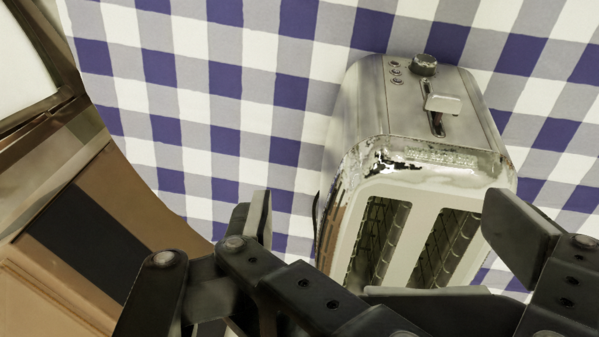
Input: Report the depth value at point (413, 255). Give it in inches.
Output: 13 inches
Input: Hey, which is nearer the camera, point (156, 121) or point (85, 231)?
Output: Point (156, 121)
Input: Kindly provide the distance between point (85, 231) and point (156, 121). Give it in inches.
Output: 17 inches
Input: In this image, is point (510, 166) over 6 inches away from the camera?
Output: Yep
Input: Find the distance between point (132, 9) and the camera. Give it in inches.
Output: 17 inches
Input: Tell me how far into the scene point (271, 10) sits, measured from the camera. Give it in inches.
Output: 16 inches
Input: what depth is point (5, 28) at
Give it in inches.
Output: 25 inches
